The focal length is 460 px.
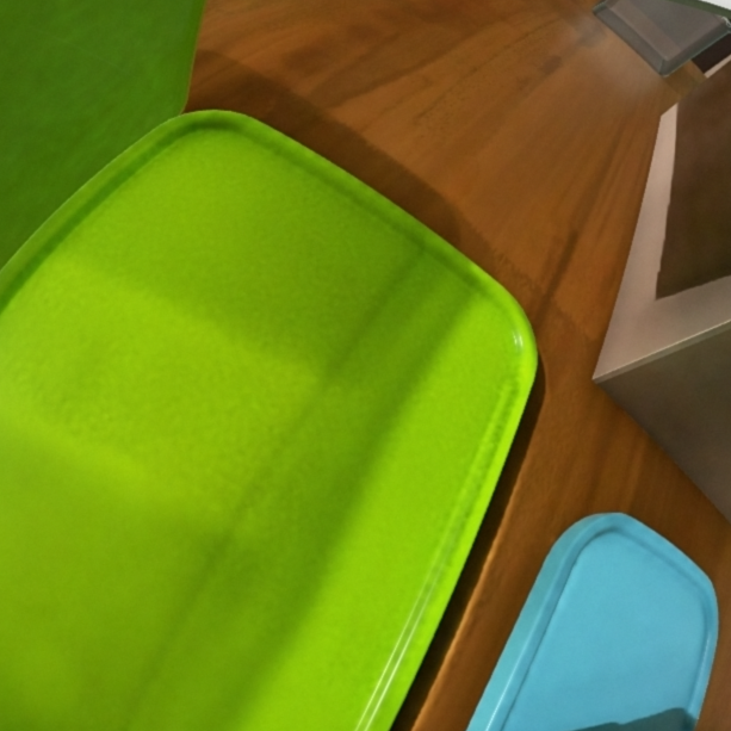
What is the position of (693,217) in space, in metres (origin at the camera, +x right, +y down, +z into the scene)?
(0.153, -0.079, 0.177)

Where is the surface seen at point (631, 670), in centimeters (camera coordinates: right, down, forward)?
(9.1, 10.4, 11.5)

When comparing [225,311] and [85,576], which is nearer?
[85,576]

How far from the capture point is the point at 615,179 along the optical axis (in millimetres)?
248

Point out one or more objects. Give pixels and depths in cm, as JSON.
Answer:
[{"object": "green plastic lid", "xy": [143, 567], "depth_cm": 9.7}]

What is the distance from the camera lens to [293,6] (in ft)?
0.666

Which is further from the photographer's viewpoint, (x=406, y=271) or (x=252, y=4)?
(x=252, y=4)

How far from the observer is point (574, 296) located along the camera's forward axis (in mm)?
191

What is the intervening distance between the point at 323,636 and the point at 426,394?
76 mm

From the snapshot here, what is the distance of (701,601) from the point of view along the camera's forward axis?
0.138 m

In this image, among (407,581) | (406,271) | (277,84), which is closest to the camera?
(407,581)

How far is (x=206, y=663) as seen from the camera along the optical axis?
92 millimetres

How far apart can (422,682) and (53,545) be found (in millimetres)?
111

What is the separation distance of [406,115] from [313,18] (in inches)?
3.45

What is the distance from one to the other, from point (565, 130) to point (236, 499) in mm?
273

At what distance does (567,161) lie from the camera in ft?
0.758

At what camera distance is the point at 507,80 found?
0.242 metres

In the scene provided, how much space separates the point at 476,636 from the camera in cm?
12.5
